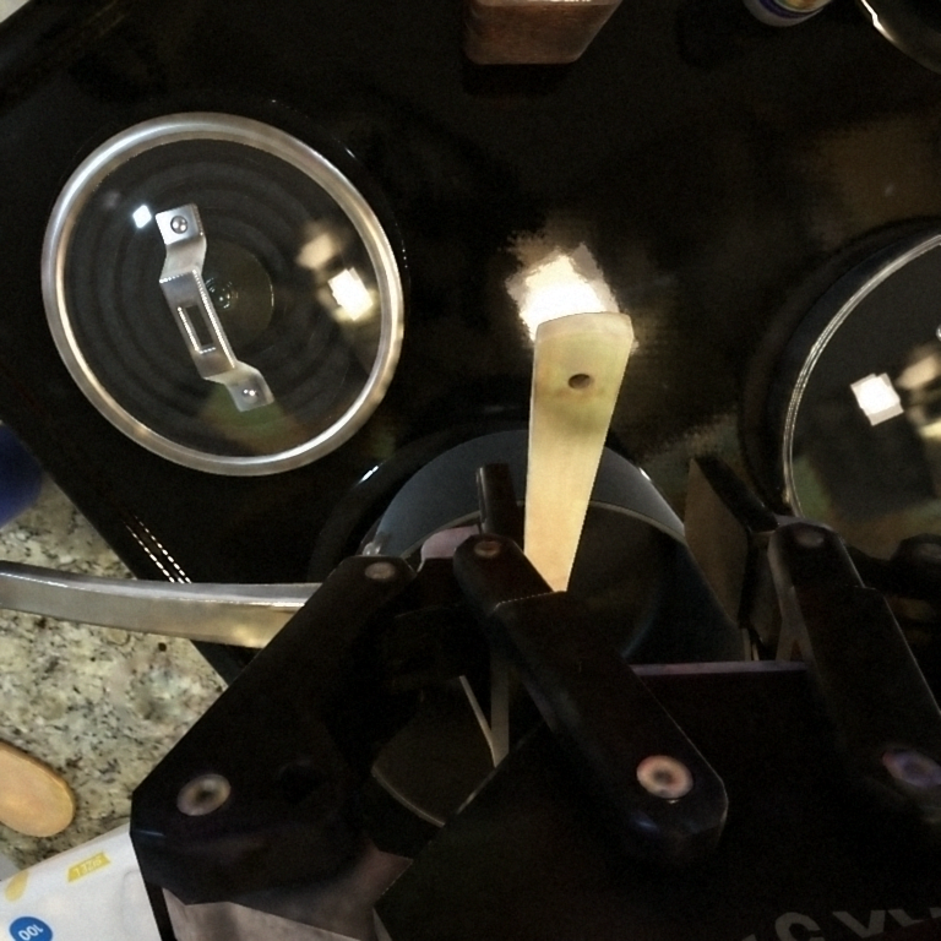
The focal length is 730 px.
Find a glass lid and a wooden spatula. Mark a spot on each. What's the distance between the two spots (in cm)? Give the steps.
Glass lid: at (208, 347), depth ≈ 33.4 cm
Wooden spatula: at (580, 392), depth ≈ 21.6 cm
Gap across the image ≈ 15.5 cm
Depth gap = 33.4 − 21.6 = 11.8 cm
Total distance = √(gap across the image² + depth gap²) = √(15.5² + 11.8²) = 19.5 cm
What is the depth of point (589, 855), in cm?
7.3
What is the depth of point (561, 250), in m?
0.376
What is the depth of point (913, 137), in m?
0.362
